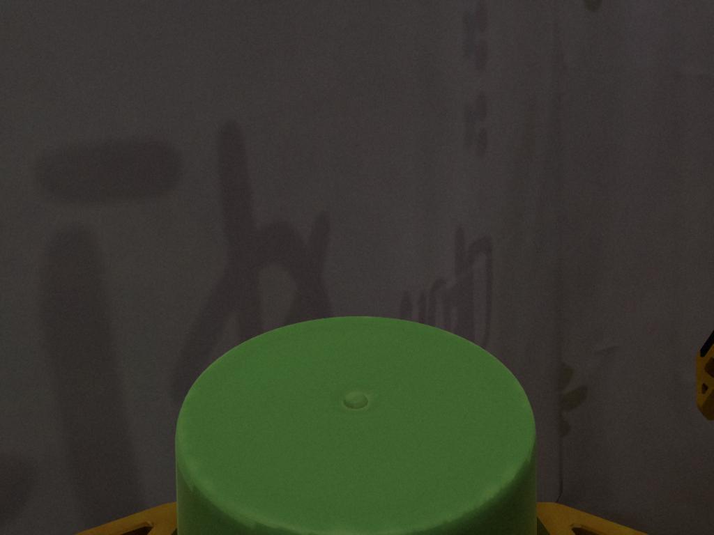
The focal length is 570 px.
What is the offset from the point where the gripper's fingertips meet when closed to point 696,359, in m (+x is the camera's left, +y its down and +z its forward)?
(-0.226, 0.019, 0.288)

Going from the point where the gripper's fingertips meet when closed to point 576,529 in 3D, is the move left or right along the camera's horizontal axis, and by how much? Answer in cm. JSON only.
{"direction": "right", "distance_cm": 3.0}

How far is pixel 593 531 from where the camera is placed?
7.8cm

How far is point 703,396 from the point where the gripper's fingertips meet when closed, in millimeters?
353

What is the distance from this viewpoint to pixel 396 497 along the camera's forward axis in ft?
0.18

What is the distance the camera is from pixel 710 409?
1.199 feet

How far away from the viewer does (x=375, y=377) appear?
0.239 ft

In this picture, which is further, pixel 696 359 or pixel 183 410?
pixel 696 359

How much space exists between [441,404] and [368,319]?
0.02 m

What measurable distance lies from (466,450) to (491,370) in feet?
0.05

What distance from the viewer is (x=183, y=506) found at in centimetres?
6.1

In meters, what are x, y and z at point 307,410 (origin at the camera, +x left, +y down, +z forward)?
(0.006, 0.017, 0.067)

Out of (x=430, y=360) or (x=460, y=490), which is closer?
(x=460, y=490)

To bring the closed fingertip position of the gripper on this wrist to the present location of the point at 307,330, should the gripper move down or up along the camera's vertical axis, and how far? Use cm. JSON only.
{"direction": "up", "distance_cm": 3.2}

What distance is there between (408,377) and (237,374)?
22 millimetres

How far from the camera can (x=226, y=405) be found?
0.07 meters

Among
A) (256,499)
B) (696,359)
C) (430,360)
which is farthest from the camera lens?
(696,359)

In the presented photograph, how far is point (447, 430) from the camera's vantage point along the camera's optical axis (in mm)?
63

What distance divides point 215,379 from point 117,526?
1.13 inches

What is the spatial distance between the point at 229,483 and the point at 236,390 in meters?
0.02

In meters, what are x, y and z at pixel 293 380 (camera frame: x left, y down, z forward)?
(0.008, 0.014, 0.072)

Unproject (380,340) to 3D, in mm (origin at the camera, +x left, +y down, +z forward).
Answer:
(-3, 10, 81)

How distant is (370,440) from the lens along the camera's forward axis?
0.203 feet

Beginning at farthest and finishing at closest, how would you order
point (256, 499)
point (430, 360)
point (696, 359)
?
point (696, 359), point (430, 360), point (256, 499)

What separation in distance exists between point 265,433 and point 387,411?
0.046 ft

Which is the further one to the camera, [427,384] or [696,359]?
[696,359]

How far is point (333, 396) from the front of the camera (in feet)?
0.23
